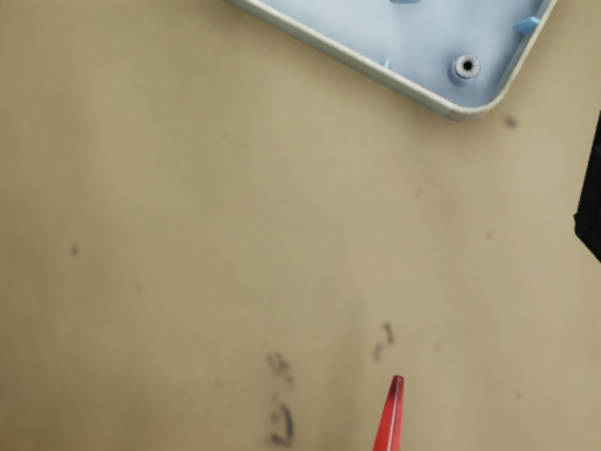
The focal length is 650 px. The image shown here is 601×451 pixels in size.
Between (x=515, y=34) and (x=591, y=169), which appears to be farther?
(x=515, y=34)

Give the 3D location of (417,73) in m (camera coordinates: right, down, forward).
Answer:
(0.036, -0.046, 0.198)

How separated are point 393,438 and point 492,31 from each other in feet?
0.40

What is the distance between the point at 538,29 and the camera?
186mm

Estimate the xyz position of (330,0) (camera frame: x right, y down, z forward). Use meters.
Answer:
(0.009, -0.069, 0.199)

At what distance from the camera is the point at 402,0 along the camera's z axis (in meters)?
0.20

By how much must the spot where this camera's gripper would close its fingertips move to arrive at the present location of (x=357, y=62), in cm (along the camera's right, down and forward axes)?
(2.0, -3.8, 10.2)

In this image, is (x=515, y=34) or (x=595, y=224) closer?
(x=595, y=224)

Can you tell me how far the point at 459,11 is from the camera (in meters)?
0.20

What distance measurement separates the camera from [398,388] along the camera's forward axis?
0.541 ft

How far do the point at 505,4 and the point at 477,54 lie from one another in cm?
1.8

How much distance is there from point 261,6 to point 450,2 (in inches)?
2.28

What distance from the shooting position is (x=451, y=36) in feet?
0.65

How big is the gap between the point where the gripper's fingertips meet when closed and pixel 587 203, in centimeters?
4.4

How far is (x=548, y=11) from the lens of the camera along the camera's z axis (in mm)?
186

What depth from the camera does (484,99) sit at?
7.75 inches

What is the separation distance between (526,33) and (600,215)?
12.6cm

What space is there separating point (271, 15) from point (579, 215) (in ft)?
0.41

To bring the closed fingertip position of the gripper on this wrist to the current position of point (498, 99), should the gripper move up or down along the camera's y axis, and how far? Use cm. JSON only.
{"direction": "up", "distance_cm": 2.6}

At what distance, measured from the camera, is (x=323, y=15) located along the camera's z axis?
199mm

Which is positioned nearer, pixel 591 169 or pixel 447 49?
pixel 591 169

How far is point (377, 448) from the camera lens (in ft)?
0.54

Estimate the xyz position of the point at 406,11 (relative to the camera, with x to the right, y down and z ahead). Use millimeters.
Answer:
(32, -65, 198)

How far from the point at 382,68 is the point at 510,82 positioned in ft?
0.12
